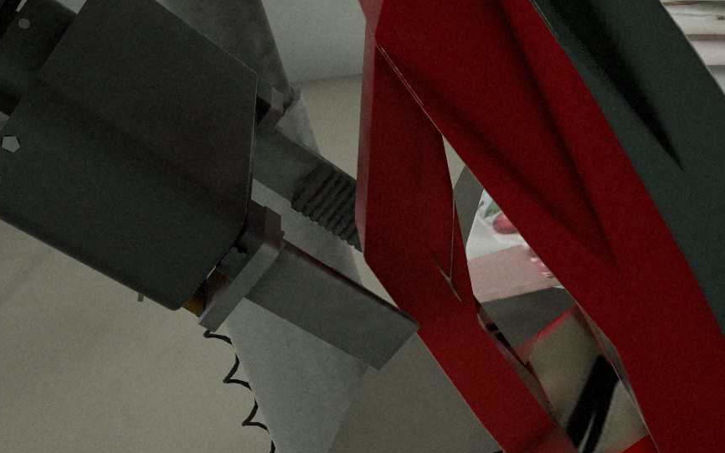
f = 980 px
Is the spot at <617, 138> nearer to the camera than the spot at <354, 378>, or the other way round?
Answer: the spot at <617, 138>
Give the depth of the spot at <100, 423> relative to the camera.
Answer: 2089 millimetres
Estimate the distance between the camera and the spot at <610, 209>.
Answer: 322 millimetres
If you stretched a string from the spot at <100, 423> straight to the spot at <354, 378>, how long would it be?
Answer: 1082 millimetres
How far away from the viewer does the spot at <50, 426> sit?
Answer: 2128 millimetres
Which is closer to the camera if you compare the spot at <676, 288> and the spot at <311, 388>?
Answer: the spot at <676, 288>
